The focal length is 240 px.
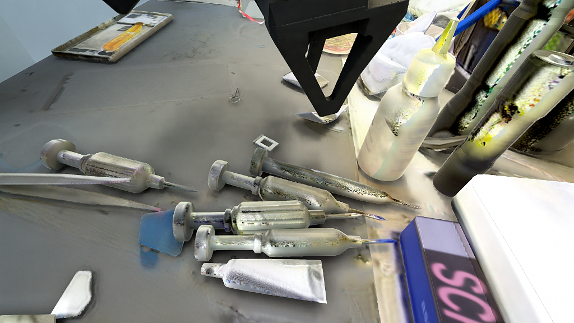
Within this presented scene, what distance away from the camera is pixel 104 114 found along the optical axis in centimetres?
21.5

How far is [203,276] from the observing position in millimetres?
127

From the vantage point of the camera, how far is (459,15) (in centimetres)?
28.4

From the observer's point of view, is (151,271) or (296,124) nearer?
(151,271)

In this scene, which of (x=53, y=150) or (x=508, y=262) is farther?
(x=53, y=150)

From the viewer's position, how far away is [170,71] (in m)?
0.27

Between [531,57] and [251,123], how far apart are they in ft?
0.60

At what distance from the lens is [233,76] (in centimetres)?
27.3

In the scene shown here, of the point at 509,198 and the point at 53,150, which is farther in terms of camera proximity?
the point at 53,150

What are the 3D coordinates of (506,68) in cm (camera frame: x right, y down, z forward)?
(14.0, -5.9, 15.2)

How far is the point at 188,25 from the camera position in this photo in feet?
1.23

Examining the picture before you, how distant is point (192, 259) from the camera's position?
5.24 inches

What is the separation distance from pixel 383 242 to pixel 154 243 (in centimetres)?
13.0

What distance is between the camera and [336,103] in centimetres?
16.6

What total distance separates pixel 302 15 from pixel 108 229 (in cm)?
15.8

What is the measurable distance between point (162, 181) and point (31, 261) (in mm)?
74

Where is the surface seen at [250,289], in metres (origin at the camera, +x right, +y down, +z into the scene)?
(-0.018, 0.061, 0.115)
